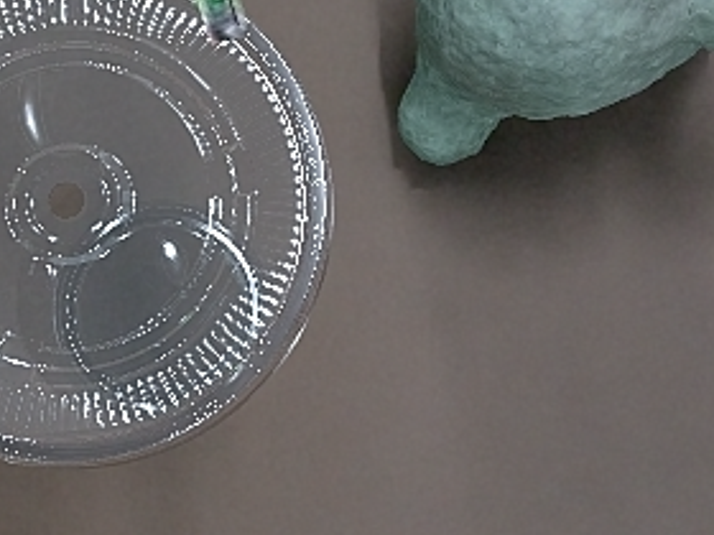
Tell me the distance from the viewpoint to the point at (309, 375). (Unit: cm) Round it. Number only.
45
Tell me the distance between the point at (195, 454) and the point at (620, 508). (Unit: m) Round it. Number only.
0.12
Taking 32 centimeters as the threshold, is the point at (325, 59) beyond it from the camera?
yes
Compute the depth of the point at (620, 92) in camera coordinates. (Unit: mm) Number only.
412
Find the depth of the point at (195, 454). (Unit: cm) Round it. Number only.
45
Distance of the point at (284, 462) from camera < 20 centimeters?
no
